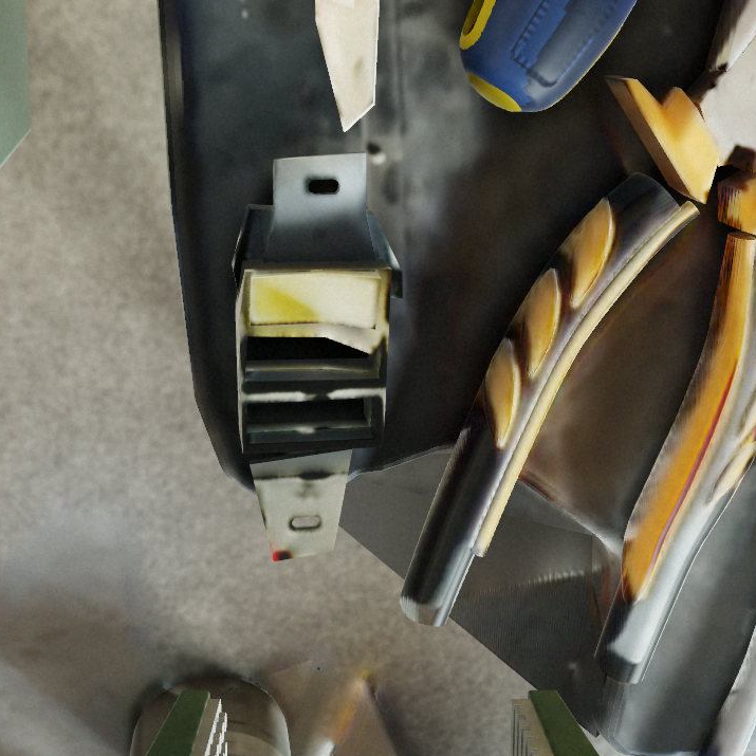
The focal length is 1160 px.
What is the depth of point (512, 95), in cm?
23.4
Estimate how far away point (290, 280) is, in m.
0.239
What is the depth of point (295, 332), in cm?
24.6
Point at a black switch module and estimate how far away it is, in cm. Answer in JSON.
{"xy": [319, 274], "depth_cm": 23.9}
